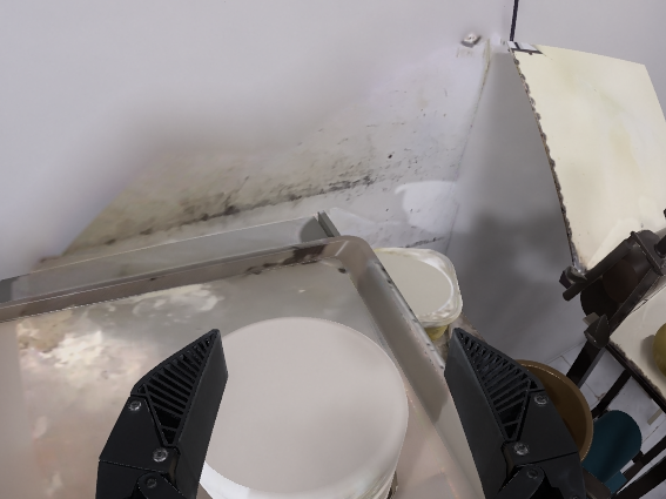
Question: Could you estimate how far the spot at column 543, row 465 is from the camera? Answer in cm. Just the number.
Answer: 9.1

Question: Can you tell how far the dough sheeter at column 605, row 285 is from the camera? Answer in cm. Just the number.
Answer: 53.4

Question: Between the spot at column 174, row 304 and the spot at column 562, row 52, what's closest to the camera?
Answer: spot at column 174, row 304

Question: distance from camera to the spot at column 222, row 424? Answer in cm. Just the number.
Answer: 20.1

Question: Tell me: the spot at column 606, row 181 or the spot at column 246, row 289, which is nearer the camera?
Answer: spot at column 246, row 289

Question: What distance is the spot at column 172, row 297 from the camera at? Answer in cm. Just the number.
Answer: 50.2

